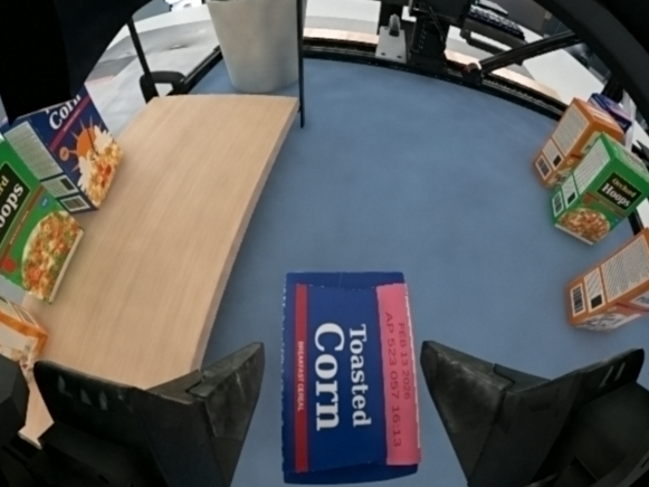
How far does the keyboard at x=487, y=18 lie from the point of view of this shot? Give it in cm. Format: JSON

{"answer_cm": 57.2}

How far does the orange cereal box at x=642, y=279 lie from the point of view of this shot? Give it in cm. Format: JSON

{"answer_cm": 12.5}

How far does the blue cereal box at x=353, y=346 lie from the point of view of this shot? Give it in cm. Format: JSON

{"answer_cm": 8.9}

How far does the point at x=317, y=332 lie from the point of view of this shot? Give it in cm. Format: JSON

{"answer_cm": 9.2}

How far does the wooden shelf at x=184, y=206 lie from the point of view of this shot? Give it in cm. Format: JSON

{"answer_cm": 21.0}

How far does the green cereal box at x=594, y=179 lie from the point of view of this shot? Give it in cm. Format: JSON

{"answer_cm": 19.5}

